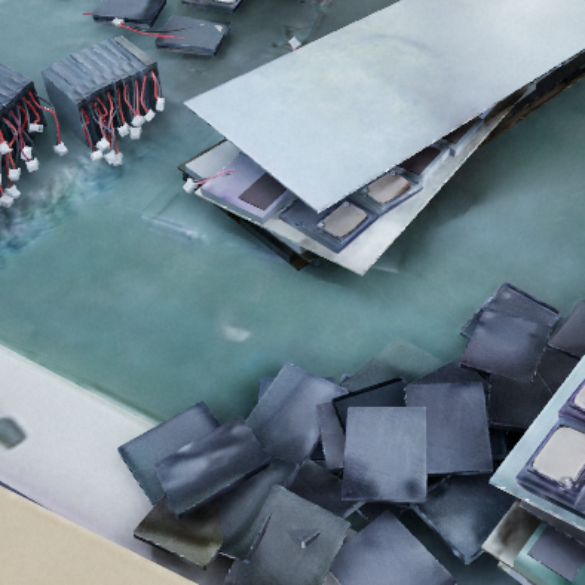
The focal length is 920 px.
Is the thin dark plate located at (190, 478) small enough across to fit a 1.4 centimetres opening? Reply YES or NO.
=> NO
Work out how far the grey plate located at (412, 64) is from the camera's viewpoint.
=> 40.7 centimetres
